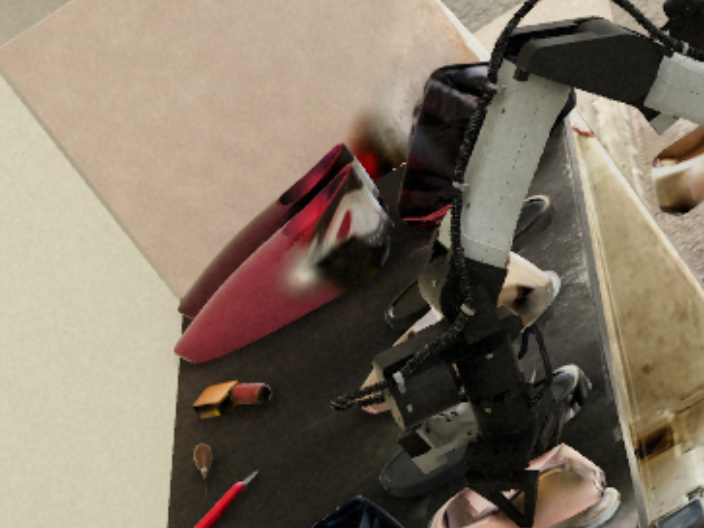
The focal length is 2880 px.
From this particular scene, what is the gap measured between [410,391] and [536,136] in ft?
0.855

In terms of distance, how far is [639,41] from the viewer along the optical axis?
259.5cm

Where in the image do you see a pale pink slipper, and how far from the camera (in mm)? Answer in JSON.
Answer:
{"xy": [469, 517], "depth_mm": 2841}

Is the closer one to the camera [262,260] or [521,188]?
[521,188]

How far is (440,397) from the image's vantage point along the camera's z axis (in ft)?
8.703

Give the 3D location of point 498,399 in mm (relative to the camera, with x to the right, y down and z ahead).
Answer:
(136, 126, 2688)

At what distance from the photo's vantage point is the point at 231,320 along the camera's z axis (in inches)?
139.45

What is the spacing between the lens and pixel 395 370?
104.13 inches

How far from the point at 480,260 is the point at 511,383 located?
13.0 centimetres

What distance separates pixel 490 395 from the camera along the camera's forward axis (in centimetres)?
267.5

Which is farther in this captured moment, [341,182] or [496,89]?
[341,182]

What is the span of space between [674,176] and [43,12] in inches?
66.20

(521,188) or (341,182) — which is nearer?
(521,188)

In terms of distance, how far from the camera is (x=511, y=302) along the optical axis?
10.170 feet

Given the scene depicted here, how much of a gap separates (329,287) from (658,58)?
37.71 inches

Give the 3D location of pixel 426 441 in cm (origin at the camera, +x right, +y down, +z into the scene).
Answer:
(7.1, 17.0, 275.7)

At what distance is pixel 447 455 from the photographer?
277.2cm

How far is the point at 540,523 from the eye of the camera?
2.754 metres
